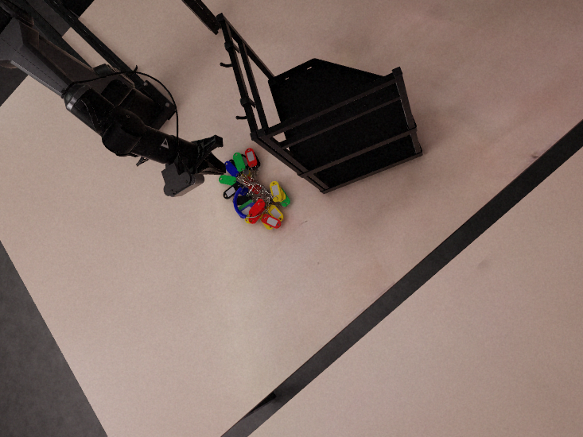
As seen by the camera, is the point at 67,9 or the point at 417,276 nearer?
the point at 67,9

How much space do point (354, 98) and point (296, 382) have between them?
1.353 meters

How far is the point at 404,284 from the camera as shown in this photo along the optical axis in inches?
64.55

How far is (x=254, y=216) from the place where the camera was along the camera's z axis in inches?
40.33

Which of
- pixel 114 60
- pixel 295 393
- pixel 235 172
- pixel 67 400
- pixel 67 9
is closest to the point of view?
pixel 235 172

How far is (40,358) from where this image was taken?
84.15 inches

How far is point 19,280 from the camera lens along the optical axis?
7.384 ft

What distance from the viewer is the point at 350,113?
0.670m

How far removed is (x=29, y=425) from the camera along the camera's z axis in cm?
210.1

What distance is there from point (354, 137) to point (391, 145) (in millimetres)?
162

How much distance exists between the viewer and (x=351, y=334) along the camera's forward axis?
5.503ft

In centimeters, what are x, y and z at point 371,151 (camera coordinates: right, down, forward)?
(17.2, -14.3, 97.4)

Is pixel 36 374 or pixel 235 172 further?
pixel 36 374

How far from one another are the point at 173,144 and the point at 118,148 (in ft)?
0.330

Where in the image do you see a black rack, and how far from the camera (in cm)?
(328, 106), 61.9 cm

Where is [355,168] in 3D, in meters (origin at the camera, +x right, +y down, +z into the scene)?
(0.137, -0.109, 0.981)

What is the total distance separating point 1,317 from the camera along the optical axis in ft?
7.391

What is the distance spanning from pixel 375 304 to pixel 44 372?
61.47 inches
